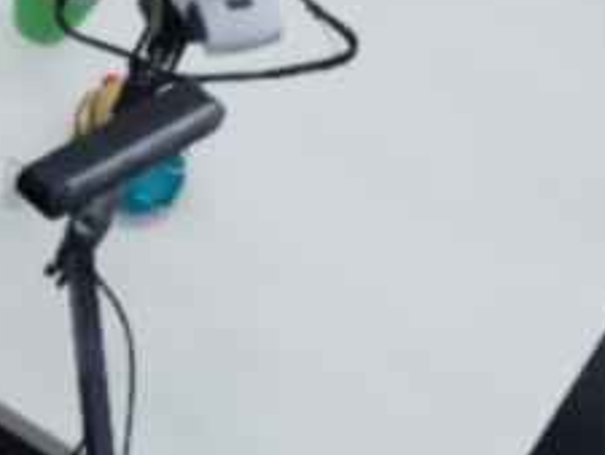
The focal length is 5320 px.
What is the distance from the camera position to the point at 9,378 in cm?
414.4

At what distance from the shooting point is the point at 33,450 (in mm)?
5055

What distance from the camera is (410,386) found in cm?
425.2

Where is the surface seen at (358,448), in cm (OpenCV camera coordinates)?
(4.5, 17.4, 420.5)

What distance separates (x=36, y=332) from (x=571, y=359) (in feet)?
1.476

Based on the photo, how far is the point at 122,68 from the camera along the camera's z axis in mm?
4341

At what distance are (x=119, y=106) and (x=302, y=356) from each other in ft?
0.872

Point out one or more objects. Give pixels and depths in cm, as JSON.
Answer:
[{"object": "green cup", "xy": [28, 12], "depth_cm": 428.7}]

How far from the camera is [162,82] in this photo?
4003mm

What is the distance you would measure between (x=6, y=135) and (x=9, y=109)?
27 millimetres

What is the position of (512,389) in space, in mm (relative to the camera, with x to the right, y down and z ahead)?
(169, 130, 4281)

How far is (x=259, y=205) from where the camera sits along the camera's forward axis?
4.306 metres

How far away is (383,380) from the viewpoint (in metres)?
4.248

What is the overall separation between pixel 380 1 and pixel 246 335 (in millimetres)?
373

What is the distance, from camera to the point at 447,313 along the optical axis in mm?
4303
